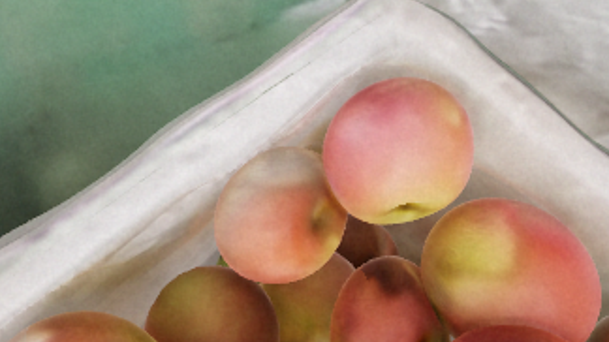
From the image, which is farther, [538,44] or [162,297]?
[538,44]

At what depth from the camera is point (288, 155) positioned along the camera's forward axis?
197mm

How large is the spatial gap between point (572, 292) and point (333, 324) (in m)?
0.099

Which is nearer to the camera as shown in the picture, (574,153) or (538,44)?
(574,153)

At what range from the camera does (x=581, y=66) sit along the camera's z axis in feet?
1.181

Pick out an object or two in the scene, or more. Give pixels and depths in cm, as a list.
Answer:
- apple (506, 241): 17.8 cm

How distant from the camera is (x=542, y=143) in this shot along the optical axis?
0.191 m

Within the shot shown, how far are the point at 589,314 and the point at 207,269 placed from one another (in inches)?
6.88

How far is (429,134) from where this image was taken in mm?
170

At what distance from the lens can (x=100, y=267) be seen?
0.572 ft

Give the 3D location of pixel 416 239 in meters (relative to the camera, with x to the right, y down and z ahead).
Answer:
(0.085, 0.051, 0.331)

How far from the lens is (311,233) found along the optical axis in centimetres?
19.3

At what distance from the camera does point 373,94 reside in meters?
0.179

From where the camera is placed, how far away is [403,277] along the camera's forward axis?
7.88 inches

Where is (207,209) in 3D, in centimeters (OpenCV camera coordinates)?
(-6.0, 2.1, 22.7)

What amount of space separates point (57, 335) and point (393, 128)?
15.1 centimetres

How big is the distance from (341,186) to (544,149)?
0.307 feet
